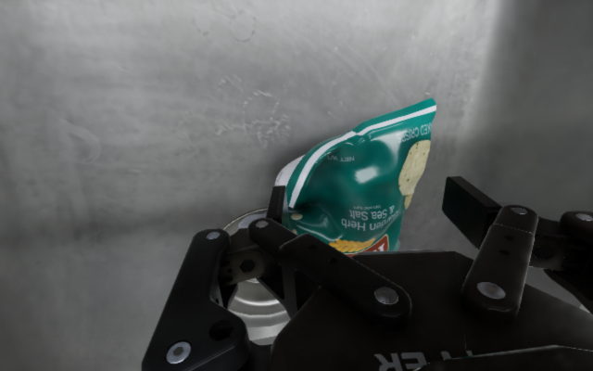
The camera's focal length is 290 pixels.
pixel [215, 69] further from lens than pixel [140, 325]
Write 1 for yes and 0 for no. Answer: 0
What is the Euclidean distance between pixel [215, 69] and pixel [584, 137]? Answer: 0.228 meters
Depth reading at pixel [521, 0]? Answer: 0.192 meters
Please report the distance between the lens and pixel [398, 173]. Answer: 0.186 meters
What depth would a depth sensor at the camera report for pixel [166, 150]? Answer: 0.197 meters
